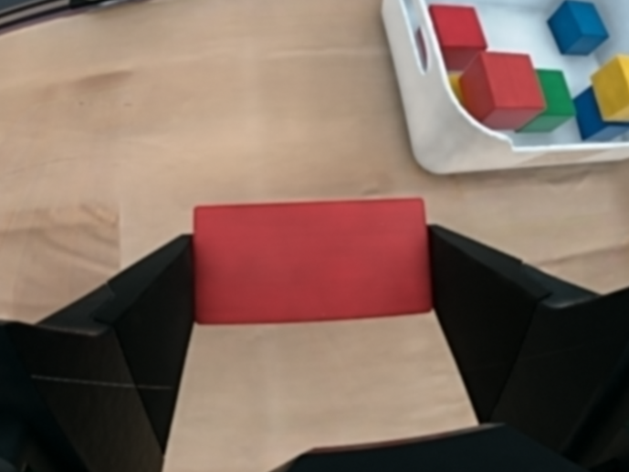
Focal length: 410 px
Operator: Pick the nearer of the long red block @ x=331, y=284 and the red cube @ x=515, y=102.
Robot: The long red block.
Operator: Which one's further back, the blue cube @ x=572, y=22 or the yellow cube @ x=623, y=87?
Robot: The blue cube.
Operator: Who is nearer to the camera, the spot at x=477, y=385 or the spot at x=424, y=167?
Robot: The spot at x=477, y=385.
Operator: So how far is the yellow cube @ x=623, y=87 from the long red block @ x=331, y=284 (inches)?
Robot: 8.2 inches.
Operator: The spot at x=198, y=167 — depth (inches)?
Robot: 8.4 inches.
